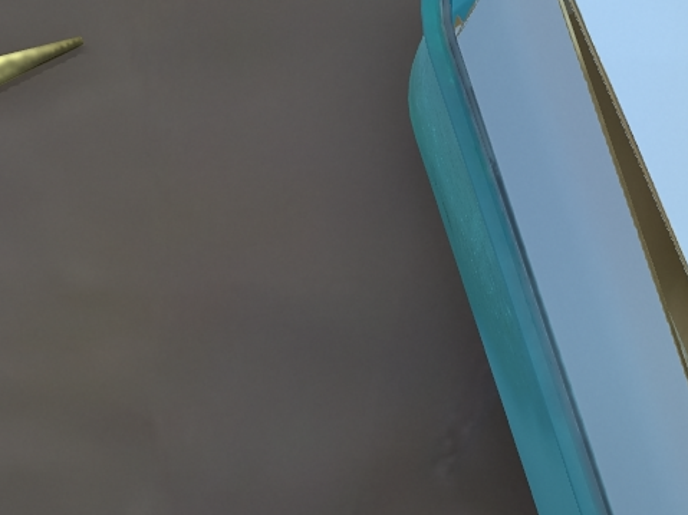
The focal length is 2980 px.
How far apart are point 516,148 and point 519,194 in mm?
13

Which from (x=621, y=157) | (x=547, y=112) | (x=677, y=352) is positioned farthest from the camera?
(x=621, y=157)

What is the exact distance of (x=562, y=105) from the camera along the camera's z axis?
1.435 feet

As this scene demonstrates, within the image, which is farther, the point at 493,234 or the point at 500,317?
the point at 500,317

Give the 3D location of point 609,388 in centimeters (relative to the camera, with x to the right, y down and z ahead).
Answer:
(4.2, 2.1, 46.9)

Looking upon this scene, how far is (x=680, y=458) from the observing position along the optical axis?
43.4 cm

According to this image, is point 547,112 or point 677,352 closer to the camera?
point 677,352

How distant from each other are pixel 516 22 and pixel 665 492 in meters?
0.075

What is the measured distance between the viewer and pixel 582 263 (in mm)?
459

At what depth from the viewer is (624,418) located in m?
0.465

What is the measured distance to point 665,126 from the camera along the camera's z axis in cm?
41.5

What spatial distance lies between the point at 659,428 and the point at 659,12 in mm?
64

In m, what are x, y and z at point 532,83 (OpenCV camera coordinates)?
(0.029, -0.027, 0.454)

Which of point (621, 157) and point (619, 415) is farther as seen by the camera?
point (621, 157)

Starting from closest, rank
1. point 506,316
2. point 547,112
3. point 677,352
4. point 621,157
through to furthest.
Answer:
point 677,352, point 547,112, point 506,316, point 621,157

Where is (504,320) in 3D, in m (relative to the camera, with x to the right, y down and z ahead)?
(0.026, 0.010, 0.482)

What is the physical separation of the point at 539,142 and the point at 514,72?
1.2cm

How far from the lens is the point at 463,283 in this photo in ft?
1.667

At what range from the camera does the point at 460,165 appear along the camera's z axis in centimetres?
48.0

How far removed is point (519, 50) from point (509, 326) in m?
0.049

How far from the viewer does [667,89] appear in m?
0.416

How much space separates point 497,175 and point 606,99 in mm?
72

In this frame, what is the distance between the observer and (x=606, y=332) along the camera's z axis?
0.457m
